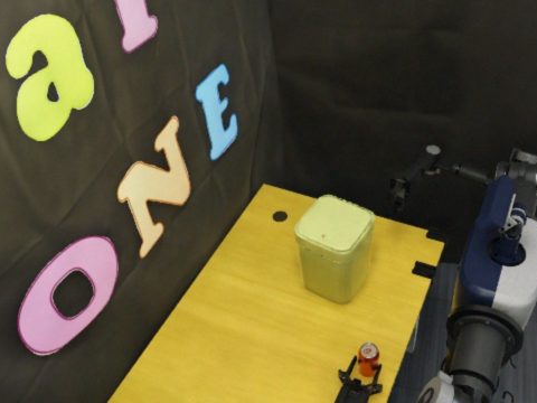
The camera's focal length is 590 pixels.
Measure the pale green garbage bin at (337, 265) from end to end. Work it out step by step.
Physical size: about 35.3 cm
Endpoints: (325, 298), (338, 198)
Size in pixels = sqrt((338 - 325)^2 + (298 - 198)^2) = 101 px
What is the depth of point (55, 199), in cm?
132.6
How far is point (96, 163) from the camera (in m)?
1.463
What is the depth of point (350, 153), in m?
2.649
